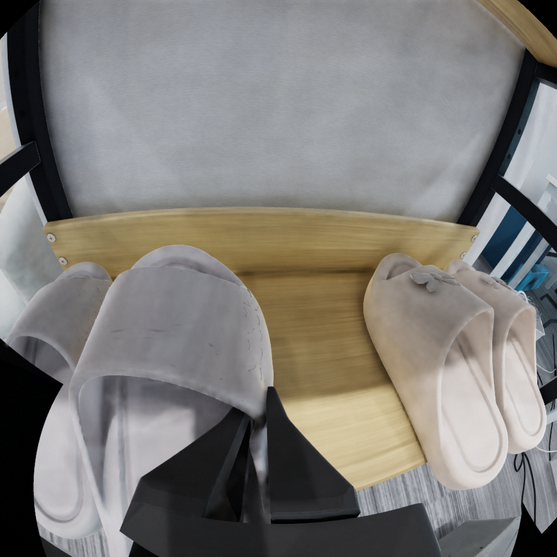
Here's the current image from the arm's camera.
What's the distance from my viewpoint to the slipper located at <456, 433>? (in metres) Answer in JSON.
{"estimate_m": 0.148}
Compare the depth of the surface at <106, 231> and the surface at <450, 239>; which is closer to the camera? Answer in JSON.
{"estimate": "surface at <106, 231>"}
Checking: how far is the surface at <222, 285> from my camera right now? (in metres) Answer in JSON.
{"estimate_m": 0.134}
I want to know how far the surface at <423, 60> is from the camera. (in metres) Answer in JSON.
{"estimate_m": 0.159}
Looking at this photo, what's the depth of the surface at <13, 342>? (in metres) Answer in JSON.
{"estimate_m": 0.123}
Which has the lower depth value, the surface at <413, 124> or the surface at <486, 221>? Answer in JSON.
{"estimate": "surface at <413, 124>"}
